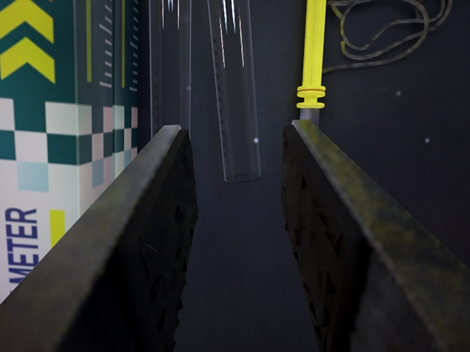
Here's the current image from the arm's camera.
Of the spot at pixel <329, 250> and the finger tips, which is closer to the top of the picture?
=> the finger tips
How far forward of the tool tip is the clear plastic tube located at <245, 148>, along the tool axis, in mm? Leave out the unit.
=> 63
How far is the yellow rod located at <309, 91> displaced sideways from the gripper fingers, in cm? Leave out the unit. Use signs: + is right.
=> +3.5
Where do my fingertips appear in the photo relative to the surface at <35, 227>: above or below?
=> above
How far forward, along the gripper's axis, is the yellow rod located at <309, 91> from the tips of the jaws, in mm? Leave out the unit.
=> 76
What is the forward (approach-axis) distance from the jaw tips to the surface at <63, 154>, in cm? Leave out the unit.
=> 2.6
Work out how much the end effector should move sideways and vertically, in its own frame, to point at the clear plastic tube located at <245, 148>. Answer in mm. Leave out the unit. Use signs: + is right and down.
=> +5, +17
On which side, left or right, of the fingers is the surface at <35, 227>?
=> left
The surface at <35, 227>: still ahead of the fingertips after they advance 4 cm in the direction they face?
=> no
